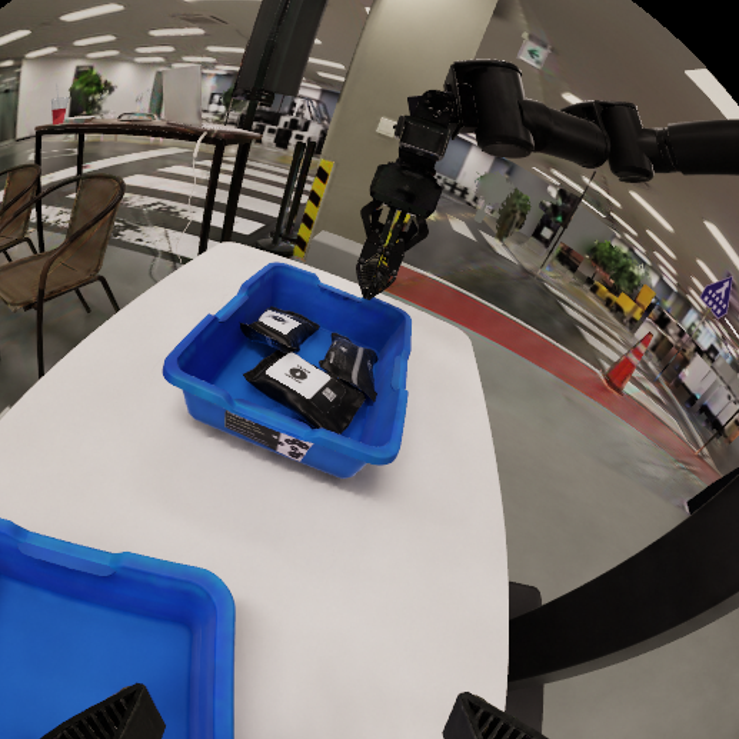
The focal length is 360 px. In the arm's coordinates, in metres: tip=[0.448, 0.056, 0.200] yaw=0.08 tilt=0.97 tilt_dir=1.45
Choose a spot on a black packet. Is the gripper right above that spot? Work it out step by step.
Black packet: at (343, 368)
Where the gripper would land: (250, 681)
Gap right in the image ≈ 0.074 m
Gap up in the image ≈ 0.351 m
Image right, in the arm's axes = (cos(yaw), sin(yaw)) = (cos(0.08), sin(0.08)) = (0.997, 0.080)
Image up, in the arm's axes = (-sin(yaw), cos(yaw)) = (-0.080, 0.997)
Move = gap right × image right + gap up × image up = 0.074 × (0.997, 0.080) + 0.351 × (-0.080, 0.997) = (0.046, 0.356) m
Goal = tip + move = (0.448, 0.056) + (0.046, 0.356) = (0.494, 0.412) m
Distance to move = √(0.046² + 0.356²) = 0.359 m
Lined up (within 0.02 m)? 0.359 ≥ 0.02, so no
